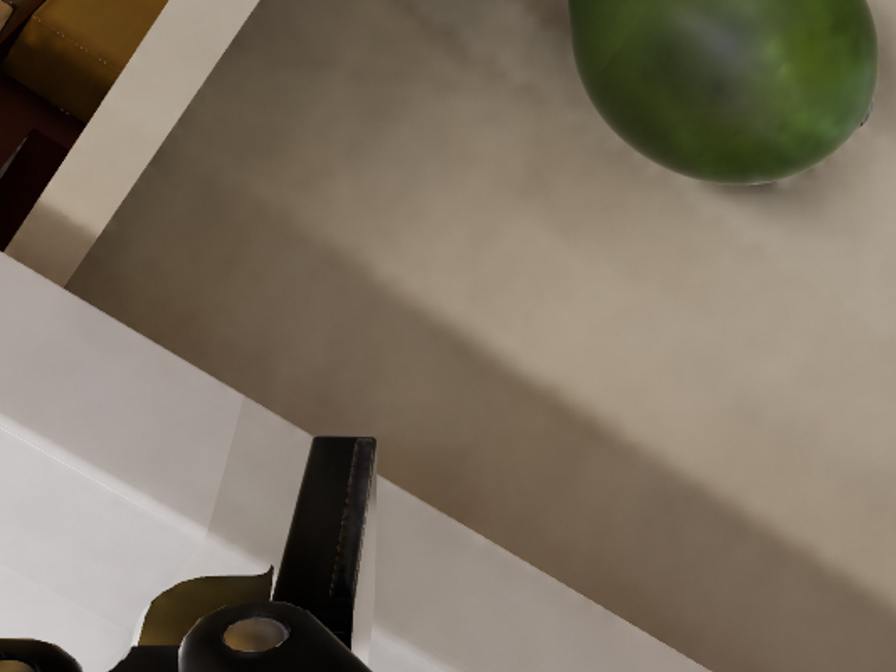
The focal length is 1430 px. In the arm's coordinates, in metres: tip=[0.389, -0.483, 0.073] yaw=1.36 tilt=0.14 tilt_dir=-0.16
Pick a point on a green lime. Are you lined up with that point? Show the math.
Green lime: at (764, 56)
Spot straight below the gripper: (599, 96)
Offset right in the picture ~ 0.029 m
Offset up in the picture ~ 0.015 m
Picture right, in the arm's axes = (cos(yaw), sin(yaw)) = (cos(1.36), sin(1.36)) = (0.209, 0.978)
Picture up, in the arm's axes = (-sin(yaw), cos(yaw)) = (-0.978, 0.209)
Move = offset right * picture right + offset up * picture up = 0.029 * (0.209, 0.978) + 0.015 * (-0.978, 0.209) = (-0.009, 0.031) m
Target = tip + move = (0.389, -0.483) + (-0.009, 0.031) = (0.380, -0.452) m
Length of the move = sqrt((-0.009)**2 + 0.031**2) = 0.032 m
Lined up (within 0.02 m)? 0.032 >= 0.02, so no
